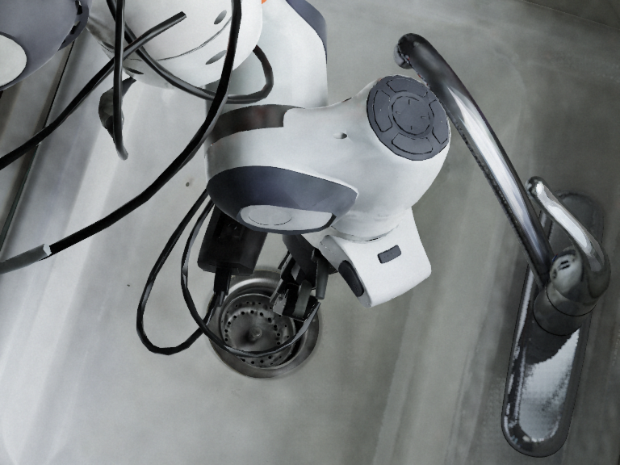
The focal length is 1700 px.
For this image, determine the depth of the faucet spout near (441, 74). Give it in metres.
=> 1.4 m
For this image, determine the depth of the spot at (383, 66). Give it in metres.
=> 1.7 m
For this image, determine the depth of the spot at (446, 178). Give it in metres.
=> 1.7 m
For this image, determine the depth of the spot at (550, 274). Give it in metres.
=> 1.4 m
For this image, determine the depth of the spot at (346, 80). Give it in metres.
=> 1.7 m
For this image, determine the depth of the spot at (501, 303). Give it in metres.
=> 1.5 m
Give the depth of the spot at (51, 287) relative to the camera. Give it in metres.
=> 1.5 m
